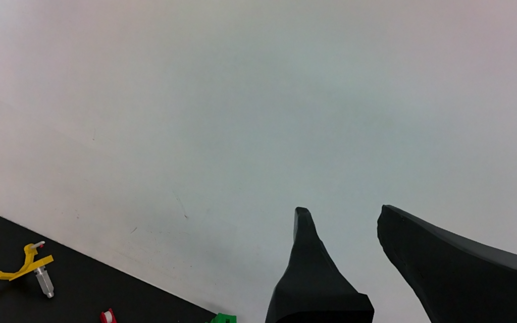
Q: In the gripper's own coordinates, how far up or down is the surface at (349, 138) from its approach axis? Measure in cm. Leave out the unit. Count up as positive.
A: -2.7
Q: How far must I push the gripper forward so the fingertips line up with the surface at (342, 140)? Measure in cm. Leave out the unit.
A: 34.8
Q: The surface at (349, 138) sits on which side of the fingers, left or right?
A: right
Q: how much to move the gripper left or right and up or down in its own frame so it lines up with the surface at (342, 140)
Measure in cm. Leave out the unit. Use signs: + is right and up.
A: 13.2, -3.2
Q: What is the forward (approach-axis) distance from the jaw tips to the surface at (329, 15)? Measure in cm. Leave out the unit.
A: 36.4
